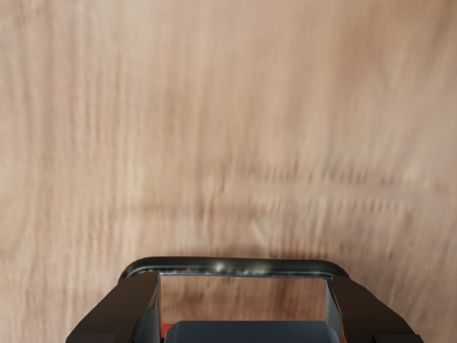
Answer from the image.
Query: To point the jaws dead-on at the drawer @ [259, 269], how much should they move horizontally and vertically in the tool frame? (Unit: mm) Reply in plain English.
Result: To line the gripper up with the drawer @ [259, 269] in its own frame, it should move 9 mm right and 15 mm down.
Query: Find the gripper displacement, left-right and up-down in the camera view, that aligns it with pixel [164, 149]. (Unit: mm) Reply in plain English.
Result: Relative to where the gripper currently aims, pixel [164, 149] lies 35 mm left and 26 mm up.
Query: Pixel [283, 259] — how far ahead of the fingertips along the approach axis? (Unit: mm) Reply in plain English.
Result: The gripper's remaining advance to be level with pixel [283, 259] is 43 mm.
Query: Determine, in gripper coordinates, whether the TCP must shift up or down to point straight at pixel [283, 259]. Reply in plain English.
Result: For pointing at pixel [283, 259], the required vertical shift in gripper coordinates is down.
